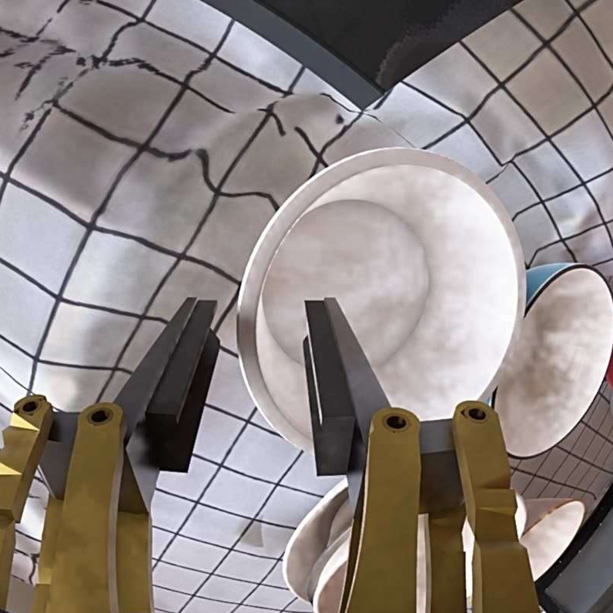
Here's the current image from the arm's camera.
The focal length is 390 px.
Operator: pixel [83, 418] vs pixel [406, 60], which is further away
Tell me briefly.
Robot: Pixel [406, 60] is further away.
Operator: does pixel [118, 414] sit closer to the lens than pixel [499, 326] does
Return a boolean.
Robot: True
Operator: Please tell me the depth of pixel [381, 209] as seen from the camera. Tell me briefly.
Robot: Approximately 21.8 centimeters.
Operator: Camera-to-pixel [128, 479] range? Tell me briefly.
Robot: Around 7.1 centimeters.
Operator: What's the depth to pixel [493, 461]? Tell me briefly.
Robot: It's 6.2 centimeters away.
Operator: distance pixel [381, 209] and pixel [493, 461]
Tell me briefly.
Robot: Close to 17.8 centimeters.
